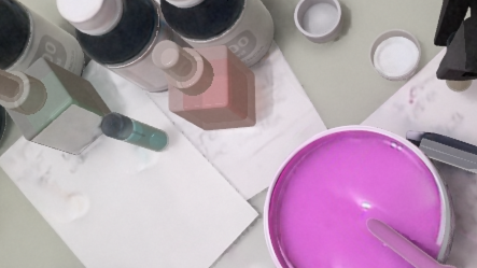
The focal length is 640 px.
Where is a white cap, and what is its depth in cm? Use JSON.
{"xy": [398, 57], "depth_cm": 38.6}
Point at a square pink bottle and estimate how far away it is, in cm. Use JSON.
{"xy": [232, 87], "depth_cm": 35.7}
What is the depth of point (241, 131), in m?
0.40
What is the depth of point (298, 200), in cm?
33.1
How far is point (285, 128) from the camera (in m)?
0.39
